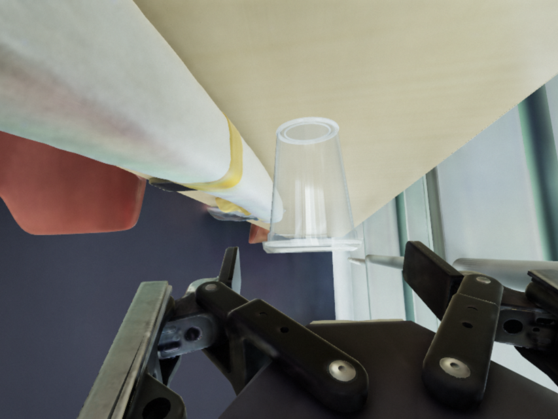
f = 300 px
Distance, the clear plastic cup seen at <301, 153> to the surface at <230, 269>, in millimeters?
It's about 171 millimeters.
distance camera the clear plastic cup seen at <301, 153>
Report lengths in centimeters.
Depth: 27.5 centimeters.
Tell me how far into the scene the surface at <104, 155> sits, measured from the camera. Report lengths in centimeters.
The camera is 12.9 centimeters from the surface at <104, 155>.
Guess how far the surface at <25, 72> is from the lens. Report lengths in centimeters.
6.7 centimeters, roughly.
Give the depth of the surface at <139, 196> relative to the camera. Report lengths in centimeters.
95.5 centimeters.
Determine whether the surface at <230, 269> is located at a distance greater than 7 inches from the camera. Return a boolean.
False
